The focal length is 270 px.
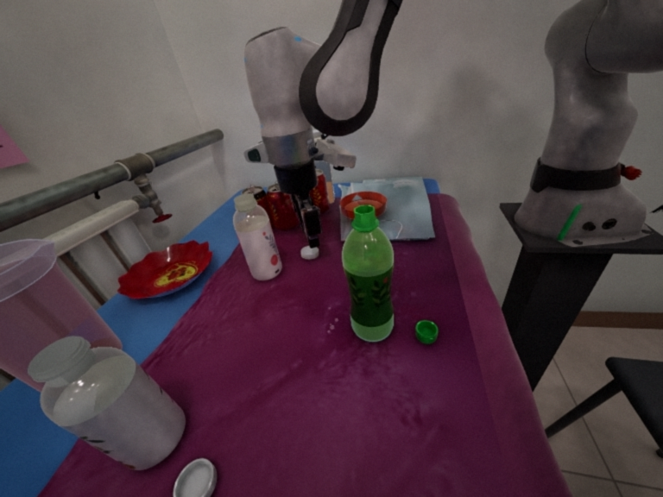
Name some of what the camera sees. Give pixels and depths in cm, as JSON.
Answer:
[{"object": "green drink bottle", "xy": [374, 298], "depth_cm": 34.0}, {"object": "stool", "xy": [649, 382], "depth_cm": 56.2}, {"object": "red dish", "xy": [155, 267], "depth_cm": 62.8}, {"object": "white cap bottle", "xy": [247, 223], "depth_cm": 47.0}]

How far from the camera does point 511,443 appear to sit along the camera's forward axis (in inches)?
10.74

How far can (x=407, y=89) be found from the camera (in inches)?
30.61

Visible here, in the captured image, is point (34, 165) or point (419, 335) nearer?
point (419, 335)

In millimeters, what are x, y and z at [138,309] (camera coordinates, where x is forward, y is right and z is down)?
(525, -381, 120)

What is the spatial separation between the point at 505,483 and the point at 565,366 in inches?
44.56

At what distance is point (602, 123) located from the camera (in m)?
0.418

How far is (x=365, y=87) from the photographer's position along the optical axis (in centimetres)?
31.9

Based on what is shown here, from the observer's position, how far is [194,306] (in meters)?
0.506

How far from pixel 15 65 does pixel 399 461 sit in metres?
0.875

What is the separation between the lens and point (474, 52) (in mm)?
707

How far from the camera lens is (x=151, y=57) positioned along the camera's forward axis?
2.441 feet

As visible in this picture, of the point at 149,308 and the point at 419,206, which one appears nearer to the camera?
the point at 149,308

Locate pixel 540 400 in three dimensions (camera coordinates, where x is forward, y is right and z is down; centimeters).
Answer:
(96.1, 75.8, 55.1)

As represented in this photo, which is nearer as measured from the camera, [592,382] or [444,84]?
[444,84]

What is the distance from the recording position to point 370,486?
25.9 centimetres

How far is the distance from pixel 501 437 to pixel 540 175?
1.539ft

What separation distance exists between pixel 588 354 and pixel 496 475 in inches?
48.19
